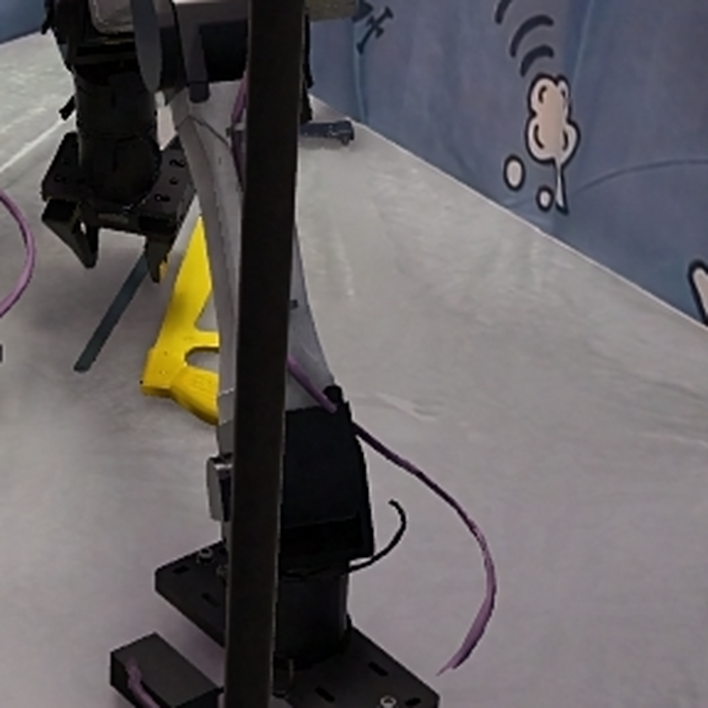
Query: How much is the distance from the spot at pixel column 296, row 559 to the spot at pixel column 232, row 367? Report lengths in cm. A rough figure will do.
Result: 12 centimetres
Query: Tell me if the spot at pixel column 244, row 303 is nearer to the camera than 50 centimetres. Yes or no?
Result: no
Query: What's the depth of the spot at pixel column 279, row 70 in this frame? Report lengths in cm. A rough figure will do.
Result: 105 centimetres
Query: For this image, determine the depth of the spot at pixel column 293, row 640. Report lengths in cm. A rough figure will do.
Result: 158 centimetres
Query: How much further from the lens than the spot at pixel column 232, row 367 is the spot at pixel column 168, row 124? Report lengths in cm. A rough figure will do.
Result: 42 centimetres
Query: Where along the depth axis is the spot at pixel column 296, row 559, counting from the camera? Report lengths in cm. A rough figure will do.
Result: 157 centimetres
Query: Camera distance of the spot at pixel column 185, row 588? Report lengths in cm. A rough figure will do.
Result: 165 centimetres
Query: Judging from the image, how far is the spot at pixel column 168, row 124 from the spot at pixel column 293, row 640? Report lengths in cm. A rough figure will do.
Result: 53 centimetres
